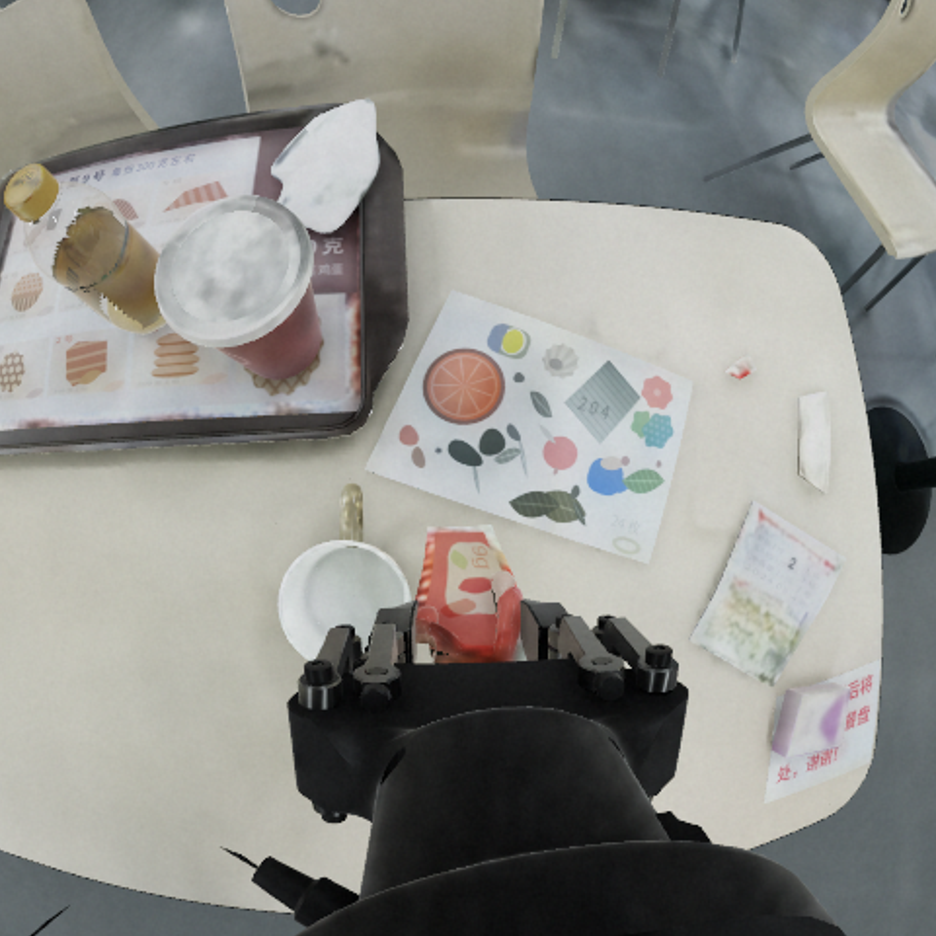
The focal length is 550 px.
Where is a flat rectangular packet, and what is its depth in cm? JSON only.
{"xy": [782, 570], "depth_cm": 37.3}
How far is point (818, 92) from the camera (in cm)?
81.2
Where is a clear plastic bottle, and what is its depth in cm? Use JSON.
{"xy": [96, 233], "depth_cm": 25.4}
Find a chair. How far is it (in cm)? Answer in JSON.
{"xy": [860, 133], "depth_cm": 88.6}
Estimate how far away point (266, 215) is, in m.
0.270
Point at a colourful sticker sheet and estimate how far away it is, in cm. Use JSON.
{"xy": [533, 420], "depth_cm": 38.6}
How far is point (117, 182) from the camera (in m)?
0.403
